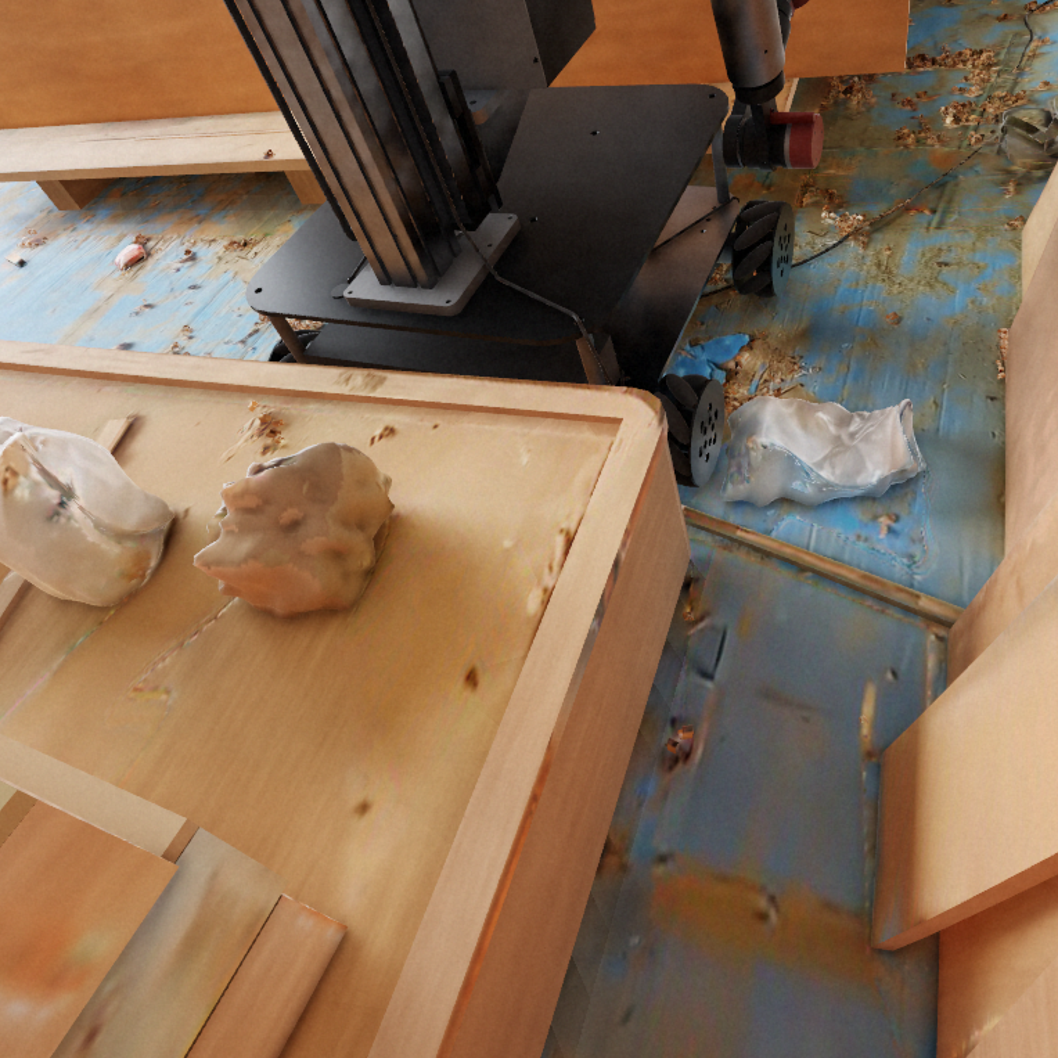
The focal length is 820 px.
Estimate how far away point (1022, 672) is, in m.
0.598
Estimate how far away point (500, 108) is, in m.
1.025
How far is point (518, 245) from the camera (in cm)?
105.1
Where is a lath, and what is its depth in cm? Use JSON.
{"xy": [947, 615], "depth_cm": 92.8}
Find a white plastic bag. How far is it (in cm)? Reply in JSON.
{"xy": [32, 485], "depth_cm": 78.2}
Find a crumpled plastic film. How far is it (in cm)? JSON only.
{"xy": [841, 442], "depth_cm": 109.8}
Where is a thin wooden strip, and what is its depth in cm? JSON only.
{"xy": [10, 590], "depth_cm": 90.3}
